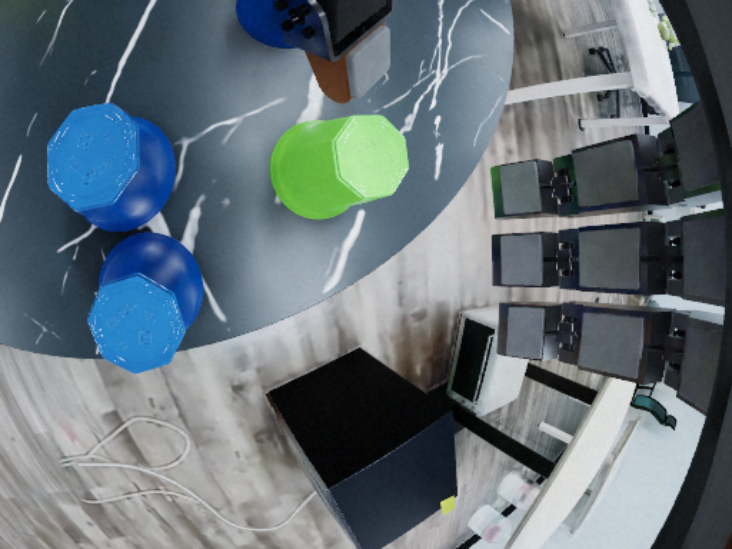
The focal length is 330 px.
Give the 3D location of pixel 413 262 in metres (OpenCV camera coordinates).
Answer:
(0.179, -0.046, 1.217)

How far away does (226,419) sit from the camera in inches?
37.02

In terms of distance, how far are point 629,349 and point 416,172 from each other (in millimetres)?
223

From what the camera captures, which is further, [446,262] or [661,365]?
[446,262]

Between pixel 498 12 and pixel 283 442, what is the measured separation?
1311mm

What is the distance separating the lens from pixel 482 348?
1264 millimetres

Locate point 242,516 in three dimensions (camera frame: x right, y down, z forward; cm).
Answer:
(-51.0, 99.9, 102.4)

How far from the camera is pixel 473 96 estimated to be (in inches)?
11.77

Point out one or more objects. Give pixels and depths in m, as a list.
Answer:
- green plastic cup [359, 163]: 0.164 m
- blue plastic cup [137, 322]: 0.121 m

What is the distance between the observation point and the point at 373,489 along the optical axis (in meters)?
0.67

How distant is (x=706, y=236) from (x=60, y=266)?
321 mm

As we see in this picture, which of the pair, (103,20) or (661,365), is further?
(103,20)

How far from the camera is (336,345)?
1.11 m

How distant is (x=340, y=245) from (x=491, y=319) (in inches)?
45.71

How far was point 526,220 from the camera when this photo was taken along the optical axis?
1.58m

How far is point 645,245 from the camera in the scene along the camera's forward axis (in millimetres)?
101

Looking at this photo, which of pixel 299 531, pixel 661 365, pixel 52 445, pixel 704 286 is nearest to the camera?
pixel 704 286

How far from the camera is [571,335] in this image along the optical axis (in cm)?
14.4
